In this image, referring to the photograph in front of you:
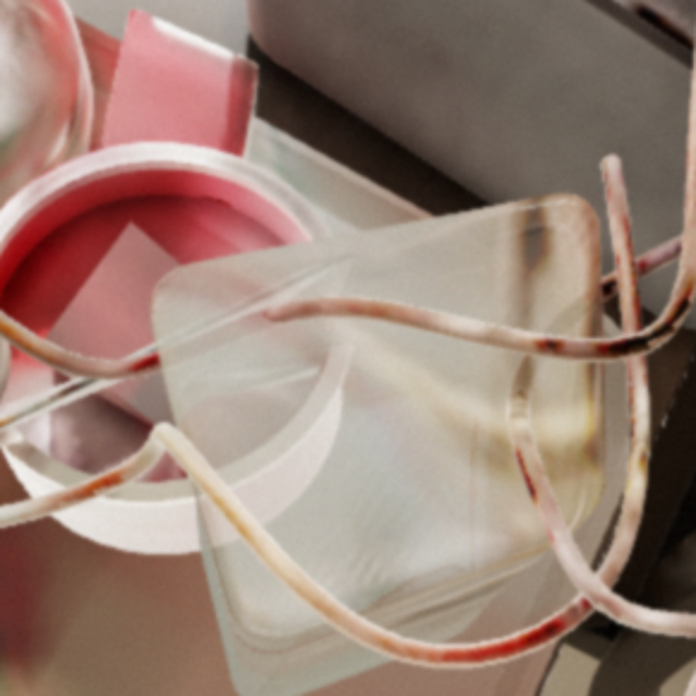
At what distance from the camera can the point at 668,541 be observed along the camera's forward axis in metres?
1.049

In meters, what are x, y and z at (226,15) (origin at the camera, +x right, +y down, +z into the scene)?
(-0.037, -0.100, 0.702)

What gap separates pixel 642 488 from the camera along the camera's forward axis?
0.461m

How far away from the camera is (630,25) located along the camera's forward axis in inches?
19.36

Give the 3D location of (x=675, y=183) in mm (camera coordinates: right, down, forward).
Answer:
(80, -40, 564)

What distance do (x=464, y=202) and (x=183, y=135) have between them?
97 mm

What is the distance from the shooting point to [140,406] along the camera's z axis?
0.607 metres

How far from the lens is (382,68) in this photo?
63.3 cm

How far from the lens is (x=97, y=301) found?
59.3 centimetres

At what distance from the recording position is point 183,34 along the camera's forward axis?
643 mm

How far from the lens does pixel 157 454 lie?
481mm

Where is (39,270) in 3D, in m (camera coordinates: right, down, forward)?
(-0.082, -0.021, 0.626)

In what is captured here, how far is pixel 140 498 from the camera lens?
57.9 centimetres
